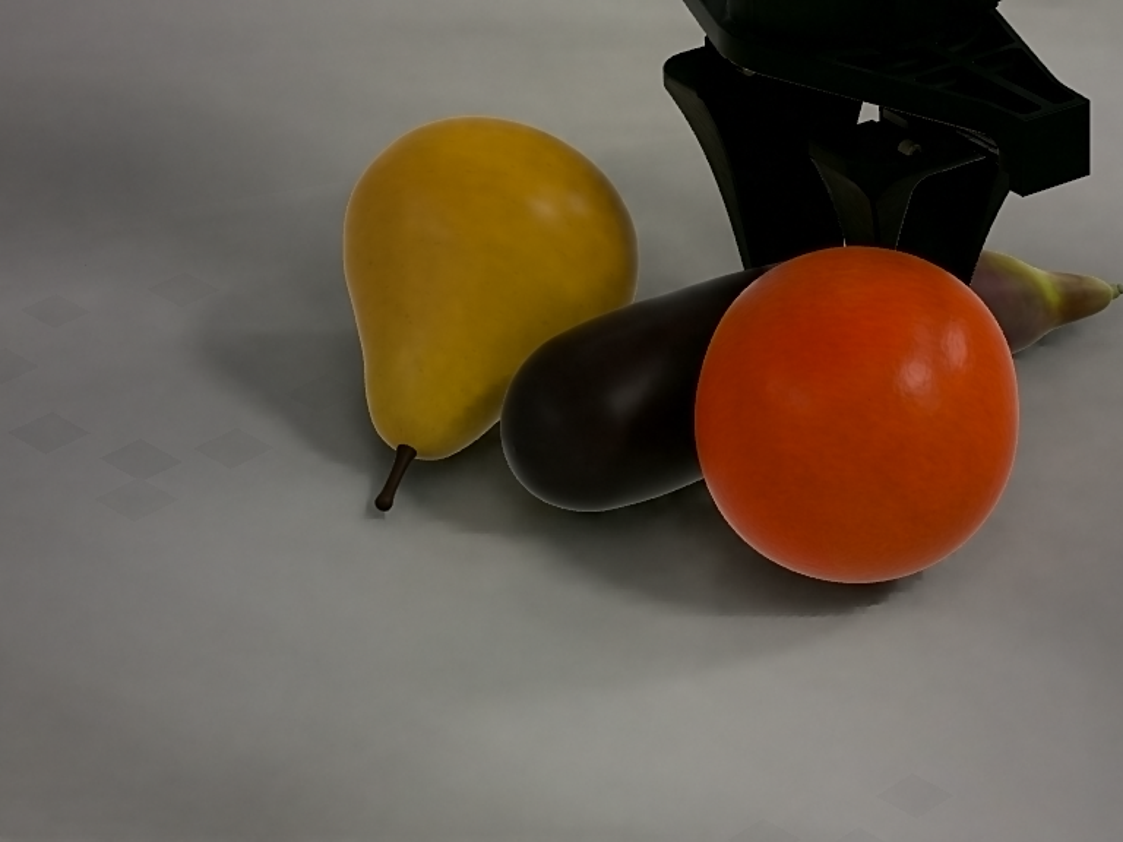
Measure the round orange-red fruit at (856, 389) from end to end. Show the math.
Real size ≈ 7.8 cm
Edges: (856, 245), (856, 583)
Size in pixels = 583 - 245 = 338 px
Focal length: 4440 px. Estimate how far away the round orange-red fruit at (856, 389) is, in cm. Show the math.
Depth = focal length × real size / size in pixels = 4440 × 7.8 / 338 = 102.5 cm
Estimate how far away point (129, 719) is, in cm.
99.3
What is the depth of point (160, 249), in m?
1.18
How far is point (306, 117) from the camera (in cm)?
125.0
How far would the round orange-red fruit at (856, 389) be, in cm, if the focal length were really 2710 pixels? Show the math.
Depth = focal length × real size / size in pixels = 2710 × 7.8 / 338 = 62.5 cm
